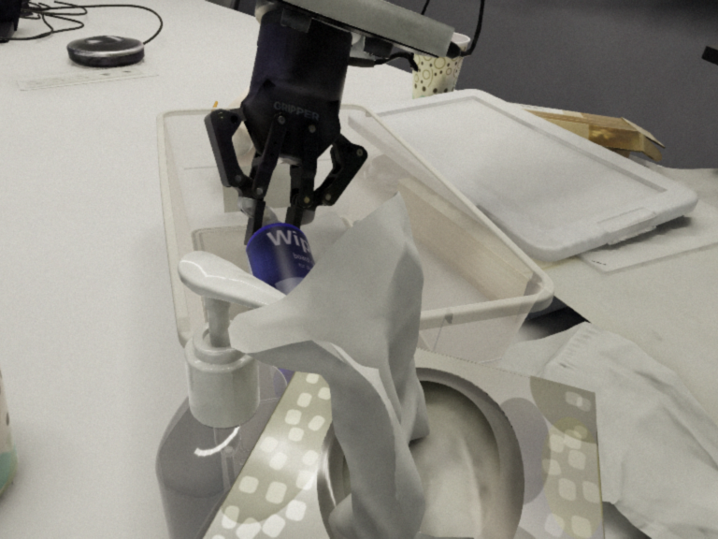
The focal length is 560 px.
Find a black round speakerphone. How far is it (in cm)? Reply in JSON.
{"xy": [119, 56], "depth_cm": 100.8}
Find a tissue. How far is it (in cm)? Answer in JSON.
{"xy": [369, 318], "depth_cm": 15.0}
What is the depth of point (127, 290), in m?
0.47
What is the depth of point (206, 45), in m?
1.20
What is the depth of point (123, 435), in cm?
34.4
